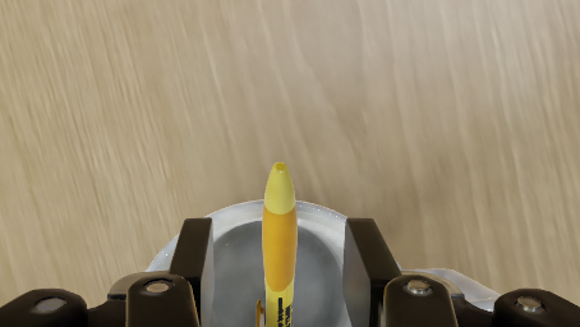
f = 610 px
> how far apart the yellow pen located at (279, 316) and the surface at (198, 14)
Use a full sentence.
As the crow flies, the yellow pen located at (279, 316) to the surface at (198, 14) is 13.7 centimetres.
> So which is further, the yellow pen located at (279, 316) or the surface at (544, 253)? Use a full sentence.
Of the two, the yellow pen located at (279, 316) and the surface at (544, 253), the farther is the surface at (544, 253).
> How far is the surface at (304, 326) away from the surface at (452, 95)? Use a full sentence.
The Euclidean distance from the surface at (304, 326) to the surface at (452, 95) measures 12.3 centimetres.
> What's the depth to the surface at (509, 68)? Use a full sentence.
The camera sees the surface at (509, 68) at a depth of 28.1 centimetres.
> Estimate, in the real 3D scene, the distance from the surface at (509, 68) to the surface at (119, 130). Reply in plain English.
Straight-line distance, the surface at (509, 68) to the surface at (119, 130): 17.7 centimetres.
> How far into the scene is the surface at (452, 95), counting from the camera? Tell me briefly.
The scene depth at the surface at (452, 95) is 27.9 centimetres.
